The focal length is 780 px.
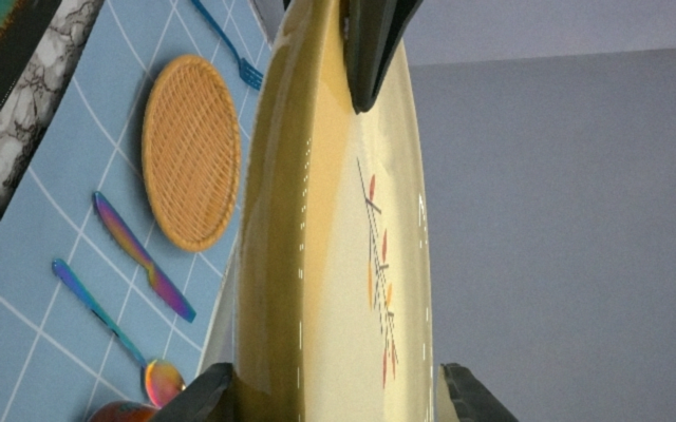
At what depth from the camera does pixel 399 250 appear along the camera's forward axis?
0.30 m

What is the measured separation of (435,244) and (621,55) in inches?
13.10

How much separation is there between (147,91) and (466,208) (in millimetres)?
364

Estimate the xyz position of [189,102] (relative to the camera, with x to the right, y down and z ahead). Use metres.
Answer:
(-0.140, -0.102, 0.736)

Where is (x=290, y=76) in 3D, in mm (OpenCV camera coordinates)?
(-8, -23, 134)

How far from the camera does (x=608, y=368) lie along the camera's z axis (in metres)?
0.71

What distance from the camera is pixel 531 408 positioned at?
2.325ft

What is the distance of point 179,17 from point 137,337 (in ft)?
0.97

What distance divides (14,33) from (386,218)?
32.3cm

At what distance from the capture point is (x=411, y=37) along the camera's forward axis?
96.0 centimetres

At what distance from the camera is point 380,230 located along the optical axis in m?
0.26

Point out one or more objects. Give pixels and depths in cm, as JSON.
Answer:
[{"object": "blue fork", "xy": [242, 62], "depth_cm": 85.6}]

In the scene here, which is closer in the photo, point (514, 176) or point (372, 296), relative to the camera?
point (372, 296)

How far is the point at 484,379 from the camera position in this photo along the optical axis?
735 millimetres

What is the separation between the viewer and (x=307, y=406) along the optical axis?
0.16 meters

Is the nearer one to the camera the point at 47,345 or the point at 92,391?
the point at 47,345

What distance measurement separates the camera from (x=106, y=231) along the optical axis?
0.62m
